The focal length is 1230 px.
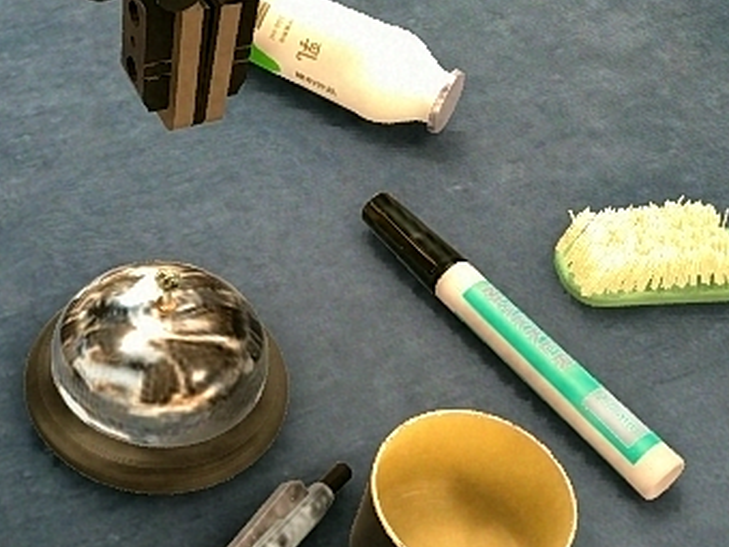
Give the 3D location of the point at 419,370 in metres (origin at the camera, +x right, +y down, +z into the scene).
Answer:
(0.018, 0.033, 0.419)

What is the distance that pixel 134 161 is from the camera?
465mm

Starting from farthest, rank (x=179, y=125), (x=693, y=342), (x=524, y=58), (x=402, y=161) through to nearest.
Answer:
(x=524, y=58) → (x=402, y=161) → (x=693, y=342) → (x=179, y=125)

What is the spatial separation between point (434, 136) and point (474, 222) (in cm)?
5.1

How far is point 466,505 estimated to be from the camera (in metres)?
0.377

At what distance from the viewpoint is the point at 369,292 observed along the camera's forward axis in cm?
44.0

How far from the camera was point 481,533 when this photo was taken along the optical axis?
371 mm

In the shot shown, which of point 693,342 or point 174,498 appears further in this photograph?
point 693,342

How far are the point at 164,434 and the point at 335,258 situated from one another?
11.7cm

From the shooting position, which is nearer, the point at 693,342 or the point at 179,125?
the point at 179,125

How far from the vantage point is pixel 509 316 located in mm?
420

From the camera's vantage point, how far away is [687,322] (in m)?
0.458

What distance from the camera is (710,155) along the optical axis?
53.2 centimetres

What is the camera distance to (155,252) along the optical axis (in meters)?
0.434

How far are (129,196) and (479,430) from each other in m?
0.168

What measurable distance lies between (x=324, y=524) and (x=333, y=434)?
0.111 ft

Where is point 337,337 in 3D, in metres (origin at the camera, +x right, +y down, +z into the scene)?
(-0.009, 0.022, 0.422)
